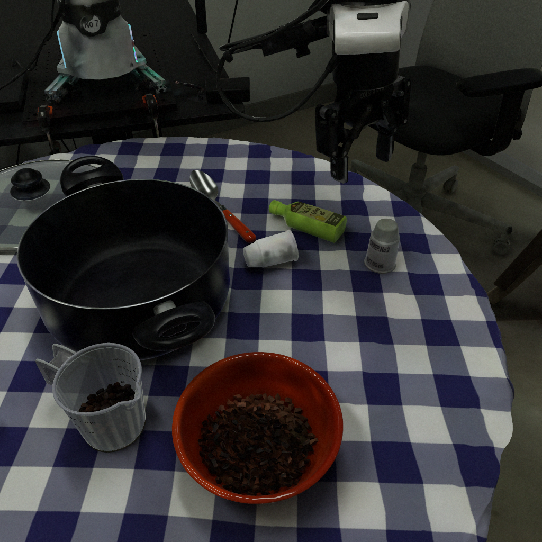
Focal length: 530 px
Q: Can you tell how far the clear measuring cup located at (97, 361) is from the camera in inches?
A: 21.5
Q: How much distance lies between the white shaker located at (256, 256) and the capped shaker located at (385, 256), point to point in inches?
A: 6.9
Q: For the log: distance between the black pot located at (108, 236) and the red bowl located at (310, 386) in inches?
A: 15.2
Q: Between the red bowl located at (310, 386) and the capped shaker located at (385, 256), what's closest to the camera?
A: red bowl
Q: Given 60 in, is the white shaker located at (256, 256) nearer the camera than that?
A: Yes
